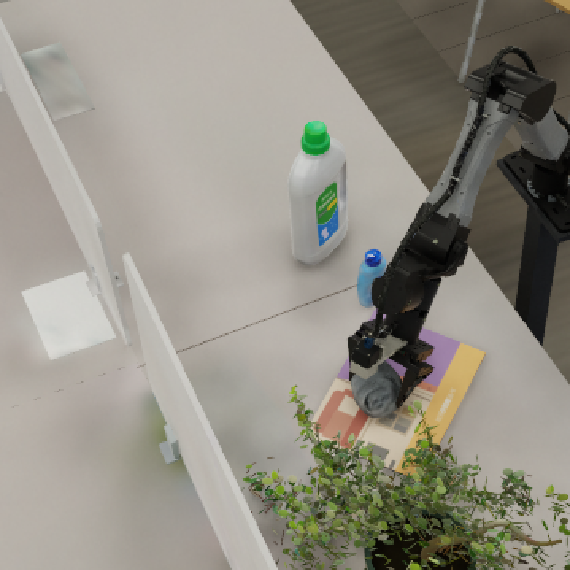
Q: How far does the point at x=219, y=126 lie from the point of view of this shot?
A: 159 cm
B: 244 cm
A: B: 244 cm
Q: What is the true 3D distance from the point at x=81, y=88 to the white bottle at pixel x=307, y=186?
A: 127 cm
B: 65 cm
A: B: 65 cm
Q: The point at x=219, y=126 and the point at x=73, y=364: distance?
A: 34 cm
B: 20 cm
C: 58 cm
A: C: 58 cm
Q: When you look at this photo, can you tell me which of the two, the point at x=485, y=123 or the point at x=329, y=223, is positioned farther away from the camera that took it?
A: the point at x=329, y=223
B: the point at x=485, y=123
A: A: the point at x=329, y=223
Q: How distant is the point at x=329, y=223 from the point at x=500, y=261?
A: 196 cm
B: 61 cm
C: 109 cm
D: 353 cm
A: C: 109 cm
